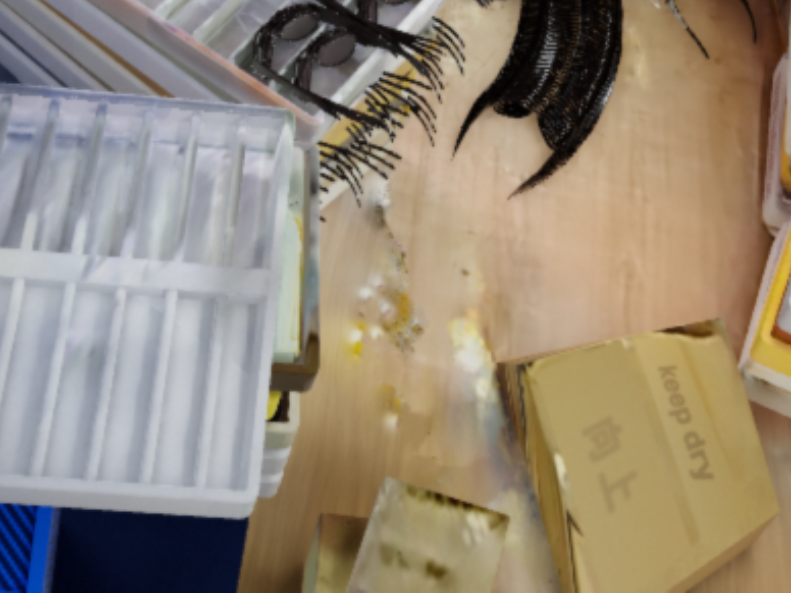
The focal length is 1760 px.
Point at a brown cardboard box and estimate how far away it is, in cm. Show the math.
Location: (669, 453)
Opposite edges: (536, 493), (756, 429)
Apparent span = √((756 - 536)² + (493 - 429)²) = 229 px
Physical span ≈ 32.8 cm
Depth = focal length × physical span / apparent span = 1760 × 32.8 / 229 = 252.1 cm
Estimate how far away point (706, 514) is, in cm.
241.1
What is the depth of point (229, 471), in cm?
200.3
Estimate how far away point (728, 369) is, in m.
2.558
